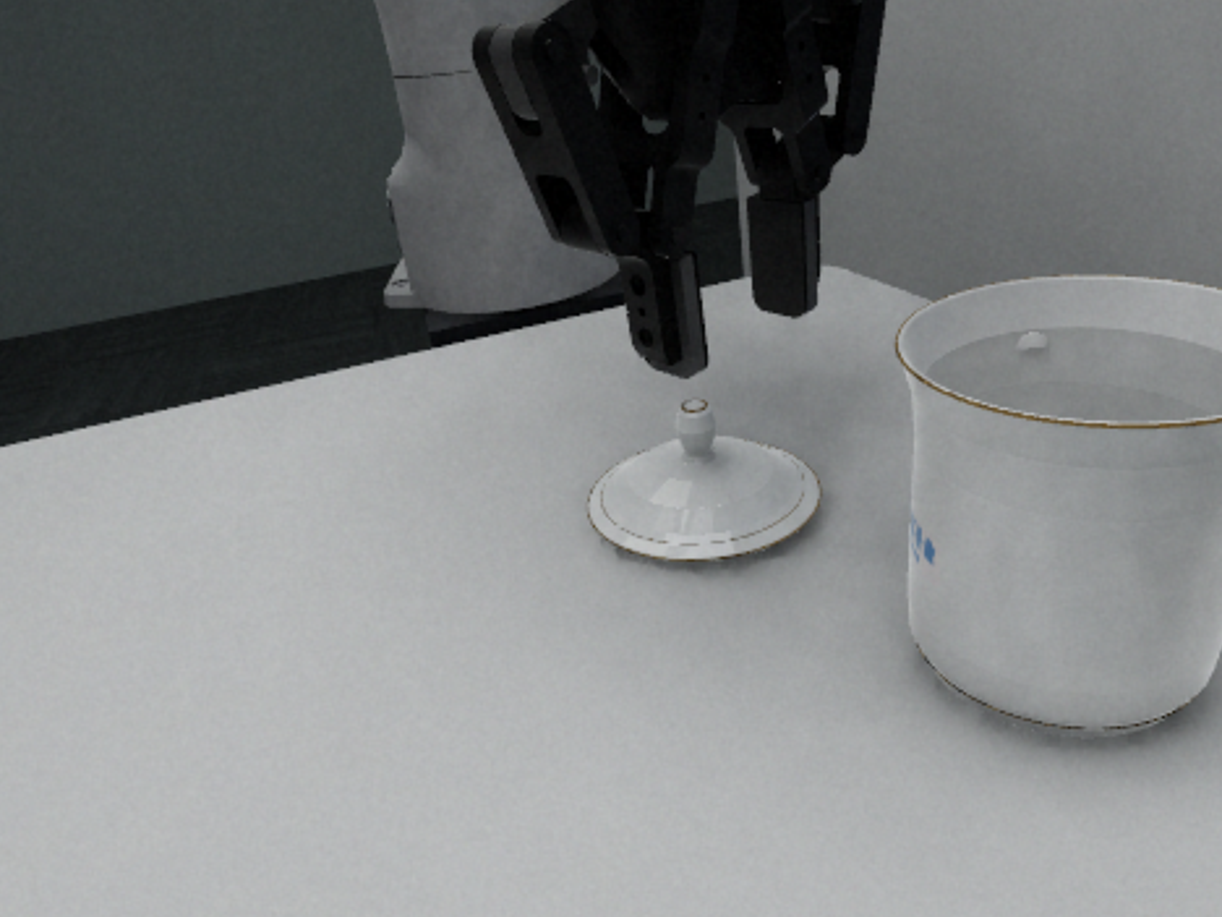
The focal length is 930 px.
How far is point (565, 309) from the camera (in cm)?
60.3
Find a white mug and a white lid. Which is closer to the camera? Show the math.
White mug: at (1061, 560), depth ≈ 21.3 cm
White lid: at (706, 515), depth ≈ 33.4 cm
Compare the depths: 21.3 < 33.4
Closer to the camera: white mug
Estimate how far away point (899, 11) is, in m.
1.019
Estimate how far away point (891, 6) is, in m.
1.032
